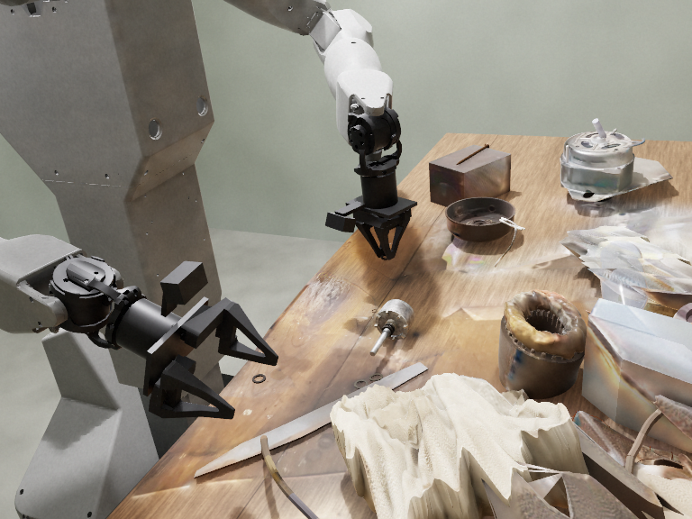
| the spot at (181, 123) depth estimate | 106.9 cm |
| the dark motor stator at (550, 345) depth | 85.4 cm |
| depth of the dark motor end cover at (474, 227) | 125.8 cm |
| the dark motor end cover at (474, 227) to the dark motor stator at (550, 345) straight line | 43.7 cm |
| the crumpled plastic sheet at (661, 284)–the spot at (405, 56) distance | 176.0 cm |
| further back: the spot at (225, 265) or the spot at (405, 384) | the spot at (225, 265) |
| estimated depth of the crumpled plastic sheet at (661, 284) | 103.3 cm |
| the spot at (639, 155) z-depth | 161.6 cm |
